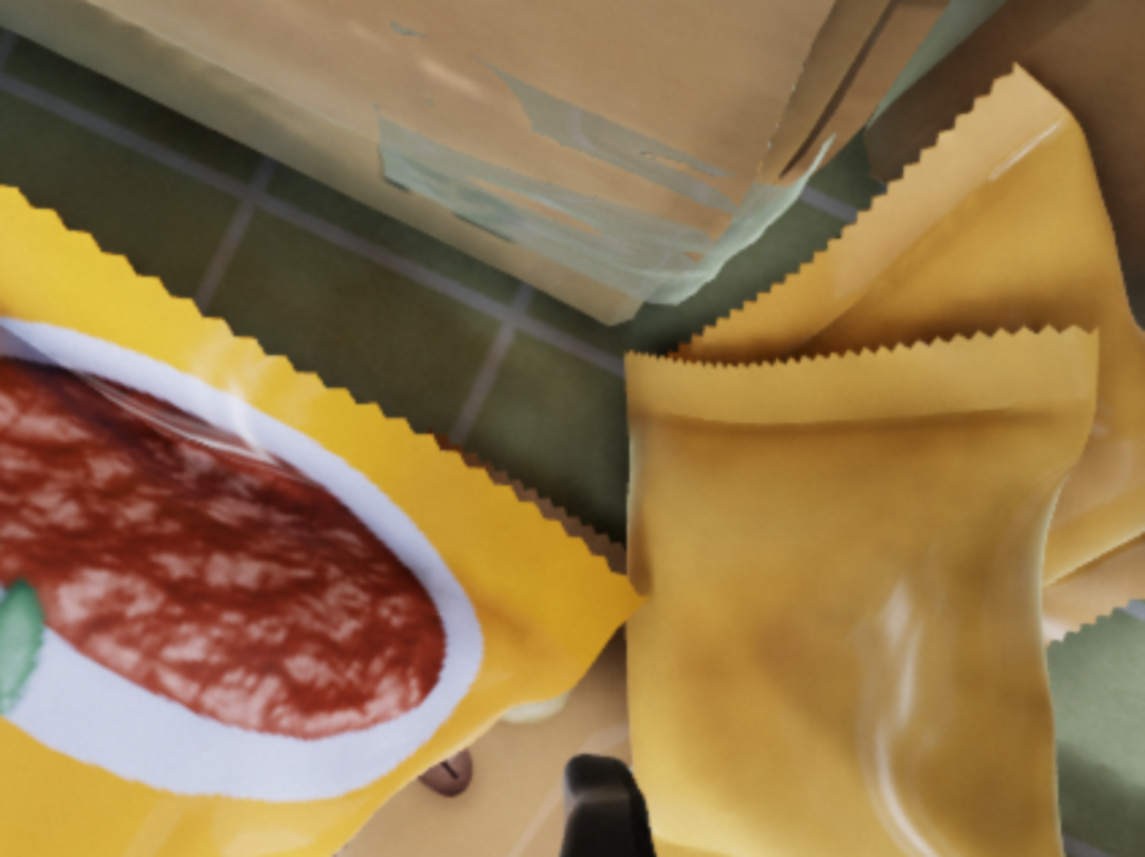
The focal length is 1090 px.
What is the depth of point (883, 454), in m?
0.124
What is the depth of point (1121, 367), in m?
0.134
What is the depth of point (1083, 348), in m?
0.111
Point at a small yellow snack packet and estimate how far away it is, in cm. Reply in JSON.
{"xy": [842, 606], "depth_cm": 12.1}
